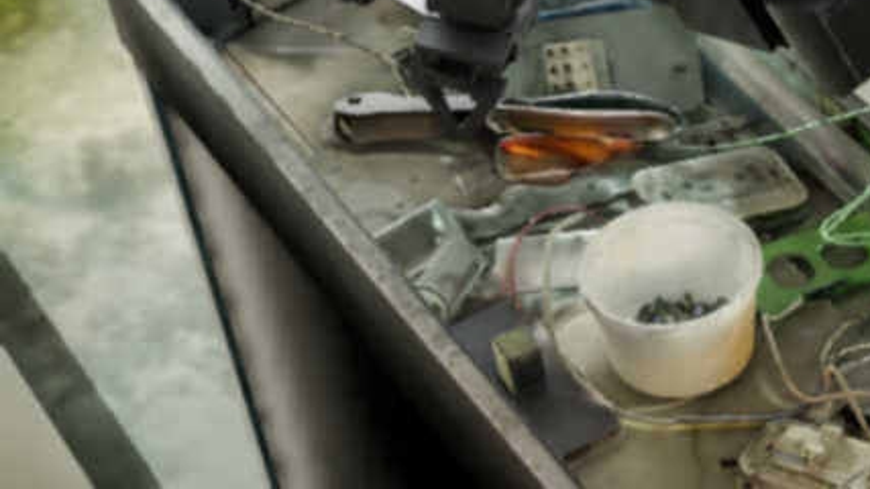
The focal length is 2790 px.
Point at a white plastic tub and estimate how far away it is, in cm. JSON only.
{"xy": [712, 351], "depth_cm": 177.8}
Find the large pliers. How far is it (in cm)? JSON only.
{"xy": [589, 106], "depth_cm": 199.0}
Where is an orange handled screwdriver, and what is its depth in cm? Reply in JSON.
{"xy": [534, 161], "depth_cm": 197.1}
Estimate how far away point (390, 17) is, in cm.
217.2
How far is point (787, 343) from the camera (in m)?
1.833
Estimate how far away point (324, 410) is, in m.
2.240
